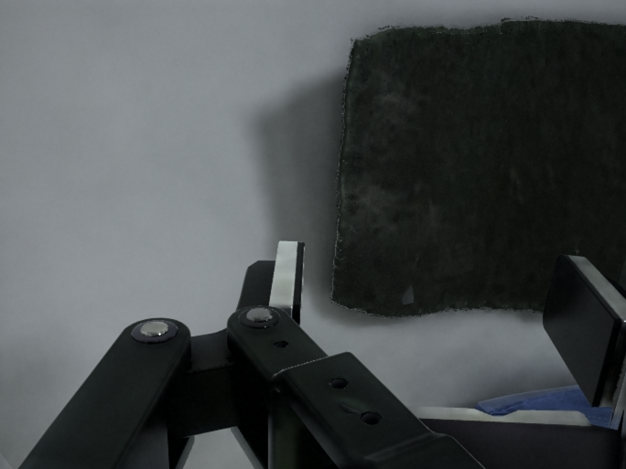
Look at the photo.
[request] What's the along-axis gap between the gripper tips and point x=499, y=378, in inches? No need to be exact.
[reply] about 4 inches
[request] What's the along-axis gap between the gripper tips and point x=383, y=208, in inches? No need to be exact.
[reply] about 3 inches
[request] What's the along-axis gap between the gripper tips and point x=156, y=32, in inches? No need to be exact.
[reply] about 4 inches
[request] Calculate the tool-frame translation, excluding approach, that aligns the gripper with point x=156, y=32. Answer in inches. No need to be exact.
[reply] 3 inches to the left; 2 inches up
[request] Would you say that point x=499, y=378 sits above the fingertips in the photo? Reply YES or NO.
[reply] NO
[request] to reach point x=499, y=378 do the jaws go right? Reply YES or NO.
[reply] YES
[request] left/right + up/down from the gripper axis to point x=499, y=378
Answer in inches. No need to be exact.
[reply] 2 inches to the right; 4 inches down
